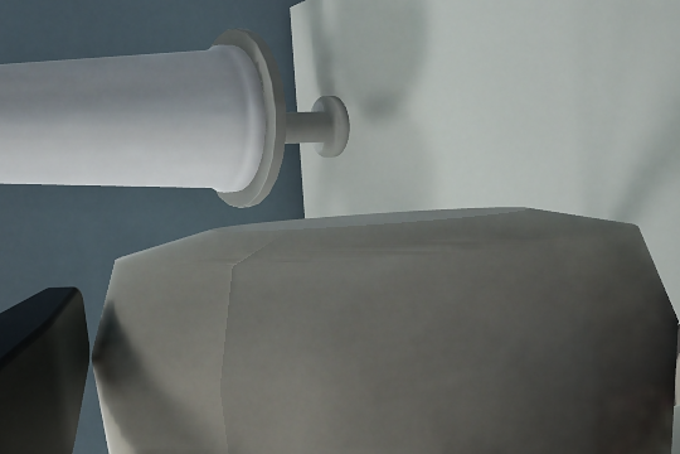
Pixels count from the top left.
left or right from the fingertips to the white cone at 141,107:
left
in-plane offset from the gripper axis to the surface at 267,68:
left: 16mm and down: 23mm
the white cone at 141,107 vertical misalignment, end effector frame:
down: 33mm
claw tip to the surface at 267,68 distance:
242mm
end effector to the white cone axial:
219mm
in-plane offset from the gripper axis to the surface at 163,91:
left: 56mm and down: 28mm
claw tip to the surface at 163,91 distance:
234mm
